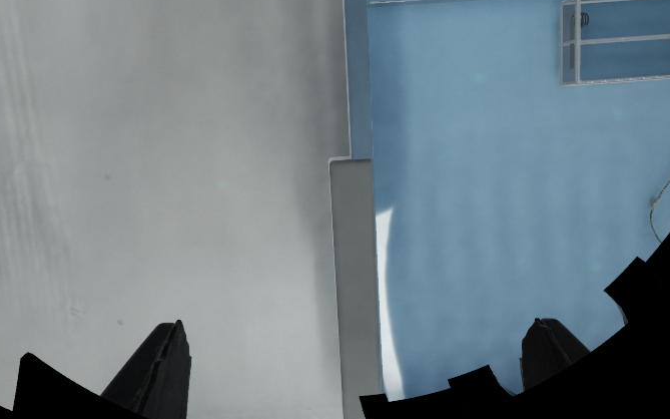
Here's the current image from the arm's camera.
### How far does the camera sit from the point at 374,59?
about 8.8 inches

### Tell me how far into the scene the point at 603,208 sits, measured from the camera.
about 9.3 inches

### Camera-to-point at 432,373 range?
about 9.7 inches

### What depth does the camera see the point at 333,403 at?
about 9.9 inches

### At what distance from the camera does the point at 277,405 appear?
about 9.8 inches

